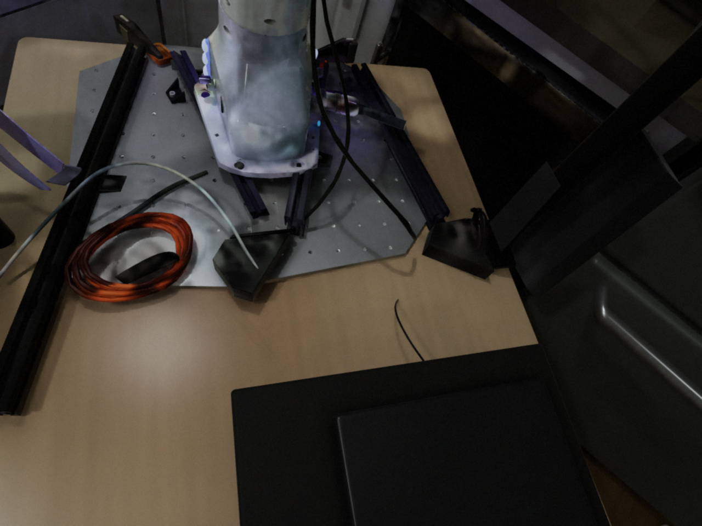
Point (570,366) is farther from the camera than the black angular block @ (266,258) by 55.7 cm.
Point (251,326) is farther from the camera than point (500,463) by 11.4 cm.
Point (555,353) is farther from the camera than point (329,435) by 67.8 cm.
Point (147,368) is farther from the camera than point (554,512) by 7.3 cm.
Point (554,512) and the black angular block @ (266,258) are 39.8 cm apart.
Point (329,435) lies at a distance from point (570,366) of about 89.2 cm.
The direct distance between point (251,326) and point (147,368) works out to 12.2 cm.
